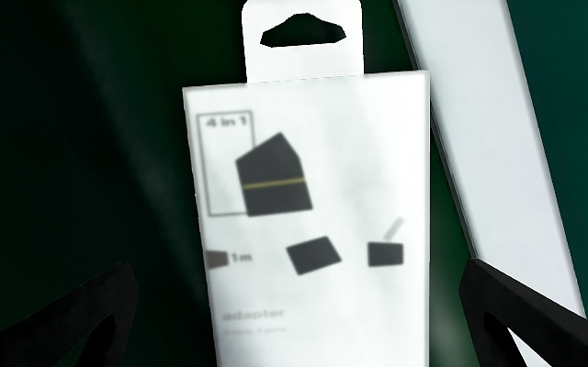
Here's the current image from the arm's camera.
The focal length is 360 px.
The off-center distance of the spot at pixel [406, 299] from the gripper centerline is 5 centimetres right.
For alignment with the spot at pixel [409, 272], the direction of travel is right.
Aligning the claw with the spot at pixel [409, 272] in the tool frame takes 5 centimetres right and 3 centimetres down.
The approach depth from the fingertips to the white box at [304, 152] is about 5 centimetres.
